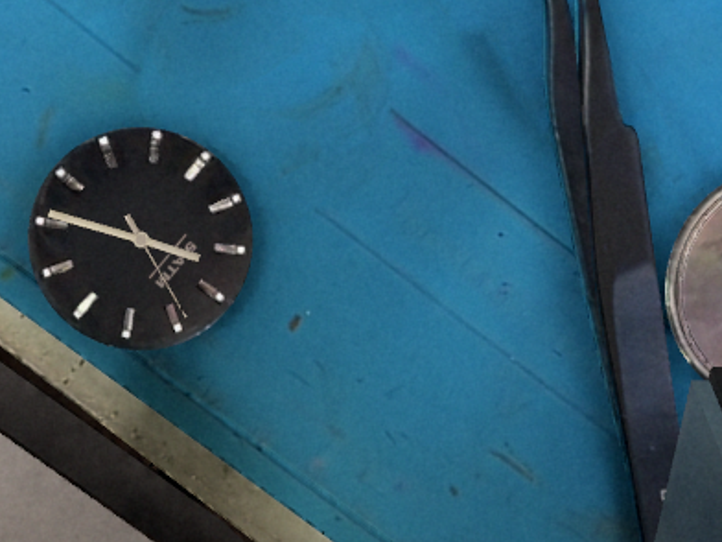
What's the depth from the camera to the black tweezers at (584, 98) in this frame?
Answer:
190 millimetres
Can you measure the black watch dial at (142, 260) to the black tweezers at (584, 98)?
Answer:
71 millimetres
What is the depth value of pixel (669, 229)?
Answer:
204 millimetres
